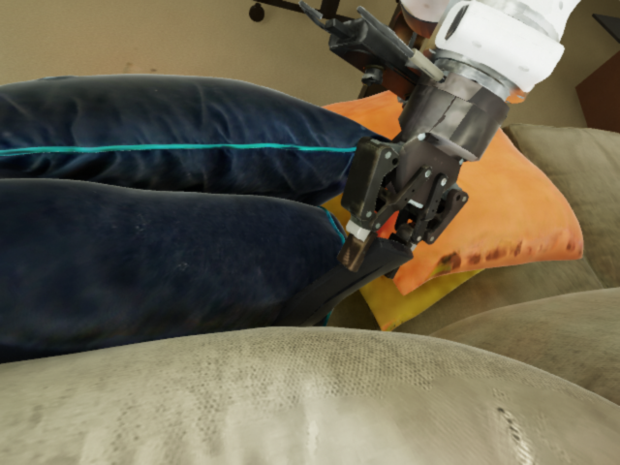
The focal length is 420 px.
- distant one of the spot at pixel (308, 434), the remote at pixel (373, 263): The remote at pixel (373, 263)
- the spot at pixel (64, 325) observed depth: 12.8 inches
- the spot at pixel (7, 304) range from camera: 12.1 inches
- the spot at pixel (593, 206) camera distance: 40.6 inches
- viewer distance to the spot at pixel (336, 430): 8.7 inches
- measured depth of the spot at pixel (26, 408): 9.0 inches
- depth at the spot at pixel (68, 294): 12.7 inches
